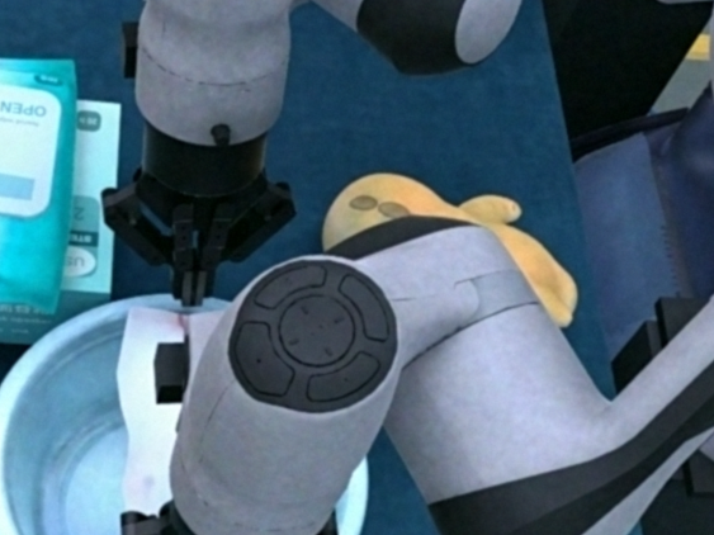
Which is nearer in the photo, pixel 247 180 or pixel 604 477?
pixel 604 477

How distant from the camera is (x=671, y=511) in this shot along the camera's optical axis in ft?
4.12

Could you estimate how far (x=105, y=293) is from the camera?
3.471 feet

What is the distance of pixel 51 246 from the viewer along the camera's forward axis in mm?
1026

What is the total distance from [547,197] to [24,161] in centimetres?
46.6

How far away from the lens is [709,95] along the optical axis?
1411 mm

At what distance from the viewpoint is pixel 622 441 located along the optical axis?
0.65 m

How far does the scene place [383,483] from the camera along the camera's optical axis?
1132mm

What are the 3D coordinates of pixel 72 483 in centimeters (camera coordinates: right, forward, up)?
(-20.3, 107.6, -15.4)

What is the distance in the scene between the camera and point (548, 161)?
4.302 ft

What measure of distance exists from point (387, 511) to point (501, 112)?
0.39m

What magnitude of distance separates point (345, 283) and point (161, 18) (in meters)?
0.26

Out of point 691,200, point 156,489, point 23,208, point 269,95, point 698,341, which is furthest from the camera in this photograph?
point 691,200

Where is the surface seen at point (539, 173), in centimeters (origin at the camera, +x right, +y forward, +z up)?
(15.8, 130.3, 8.2)

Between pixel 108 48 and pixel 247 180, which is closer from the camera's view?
pixel 247 180

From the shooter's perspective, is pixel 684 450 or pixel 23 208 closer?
pixel 684 450

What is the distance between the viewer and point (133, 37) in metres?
0.94

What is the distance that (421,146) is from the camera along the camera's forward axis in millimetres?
1290

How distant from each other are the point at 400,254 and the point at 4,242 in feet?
1.37

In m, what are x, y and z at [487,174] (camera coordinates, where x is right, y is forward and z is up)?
(0.112, 1.291, 0.080)

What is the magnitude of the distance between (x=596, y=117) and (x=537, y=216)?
1.265 feet

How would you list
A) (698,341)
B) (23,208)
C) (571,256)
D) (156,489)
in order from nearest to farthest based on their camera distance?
(698,341)
(156,489)
(23,208)
(571,256)

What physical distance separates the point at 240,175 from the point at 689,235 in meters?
0.67
